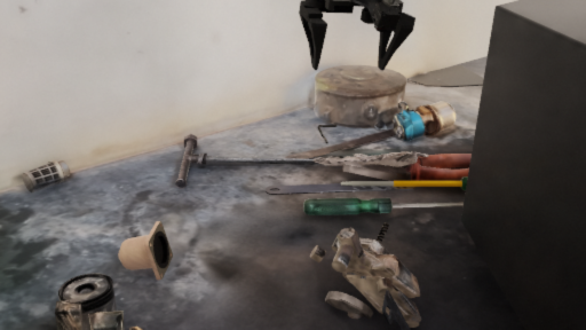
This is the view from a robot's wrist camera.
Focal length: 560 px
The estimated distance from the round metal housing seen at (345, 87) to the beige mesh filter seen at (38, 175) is 0.46 m.
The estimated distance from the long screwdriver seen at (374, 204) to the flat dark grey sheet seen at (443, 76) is 0.62 m.
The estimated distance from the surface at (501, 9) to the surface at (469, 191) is 0.17 m.
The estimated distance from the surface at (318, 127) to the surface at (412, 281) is 0.45 m.
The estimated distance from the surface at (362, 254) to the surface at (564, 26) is 0.23 m.
